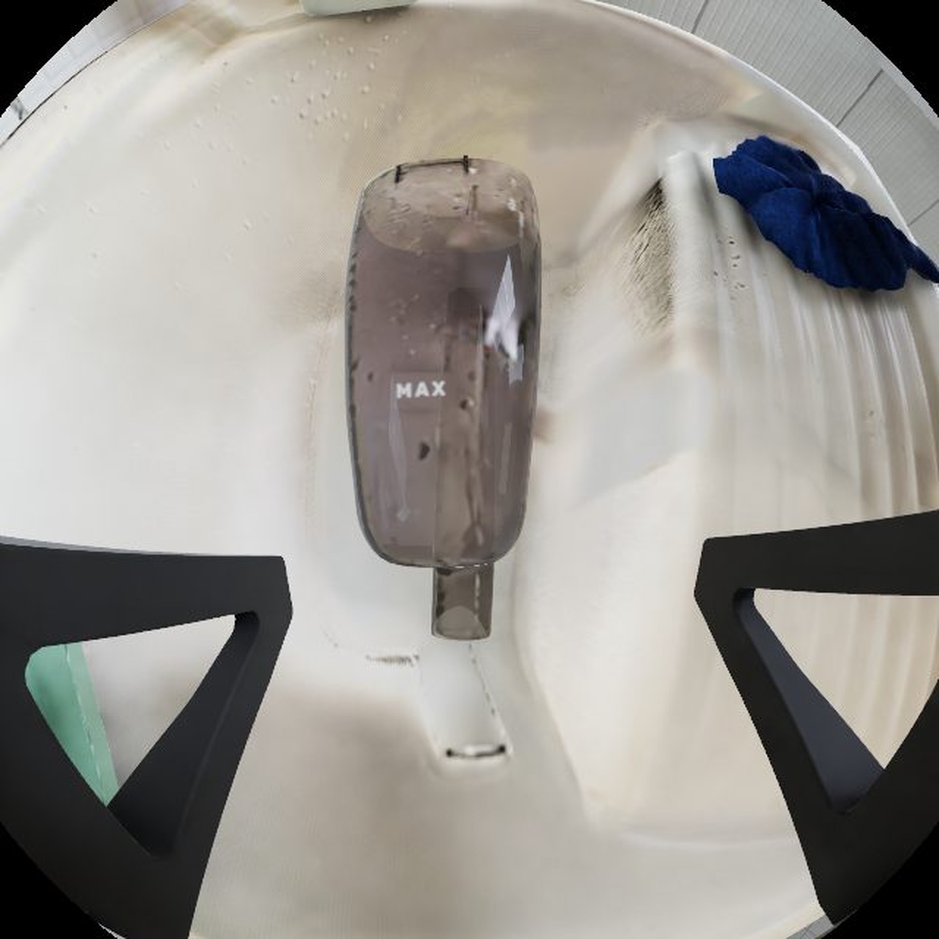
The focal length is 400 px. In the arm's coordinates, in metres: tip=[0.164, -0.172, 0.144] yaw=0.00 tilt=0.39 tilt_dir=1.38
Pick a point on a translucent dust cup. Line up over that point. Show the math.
Translucent dust cup: pixel (449, 326)
Going straight down, the gripper lands at: (465, 565)
Gap right in the picture ~ -0.009 m
Gap up in the picture ~ 0.107 m
Picture right, in the arm's axes = (cos(yaw), sin(yaw)) = (cos(0.00), sin(0.00)) = (1.000, 0.000)
Picture up, in the arm's axes = (-sin(yaw), cos(yaw)) = (0.000, 1.000)
Move = gap right * picture right + gap up * picture up = -0.009 * (1.000, 0.000) + 0.107 * (0.000, 1.000) = (-0.009, 0.107) m
Target = tip + move = (0.164, -0.172) + (-0.009, 0.107) = (0.155, -0.065) m
Length of the move = sqrt((-0.009)**2 + 0.107**2) = 0.107 m
Lined up before moving (within 0.02 m)? 0.107 >= 0.02, so no
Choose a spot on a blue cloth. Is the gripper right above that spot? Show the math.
Blue cloth: pixel (820, 231)
Going straight down, the gripper lands at: (465, 565)
Gap right in the picture ~ 0.184 m
Gap up in the picture ~ 0.160 m
Picture right, in the arm's axes = (cos(yaw), sin(yaw)) = (cos(0.00), sin(0.00)) = (1.000, 0.000)
Picture up, in the arm's axes = (-sin(yaw), cos(yaw)) = (0.000, 1.000)
Move = gap right * picture right + gap up * picture up = 0.184 * (1.000, 0.000) + 0.160 * (0.000, 1.000) = (0.184, 0.160) m
Target = tip + move = (0.164, -0.172) + (0.184, 0.160) = (0.348, -0.012) m
Length of the move = sqrt(0.184**2 + 0.160**2) = 0.244 m
Lined up (within 0.02 m)? 0.244 >= 0.02, so no
